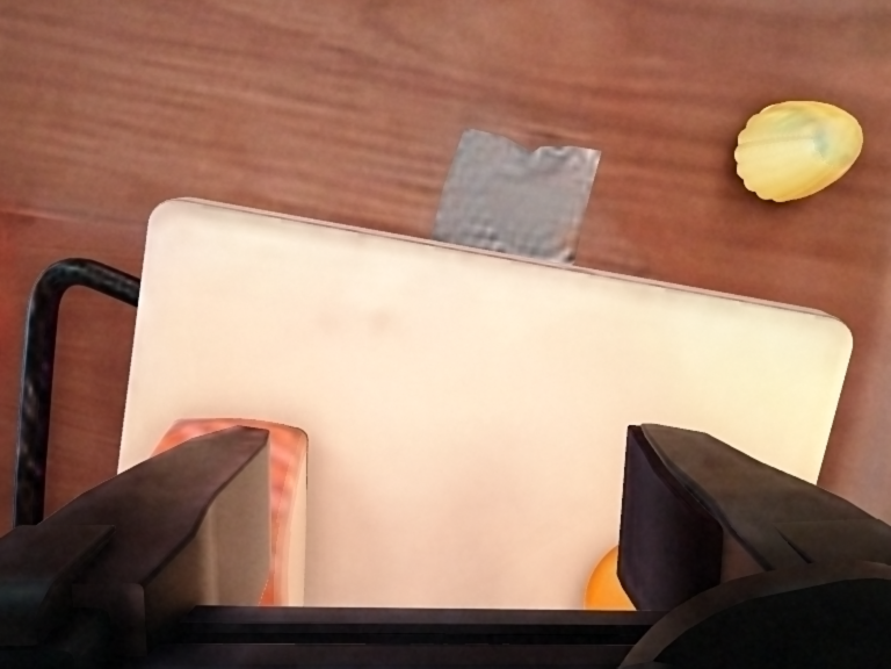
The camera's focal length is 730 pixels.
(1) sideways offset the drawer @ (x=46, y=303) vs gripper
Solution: 113 millimeters left
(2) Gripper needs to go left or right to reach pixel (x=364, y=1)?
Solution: Left
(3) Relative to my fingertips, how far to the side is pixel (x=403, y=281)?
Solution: 9 millimeters left
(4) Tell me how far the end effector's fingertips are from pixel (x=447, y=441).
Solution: About 43 millimeters
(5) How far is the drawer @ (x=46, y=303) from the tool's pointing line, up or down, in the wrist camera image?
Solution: 19 millimeters up
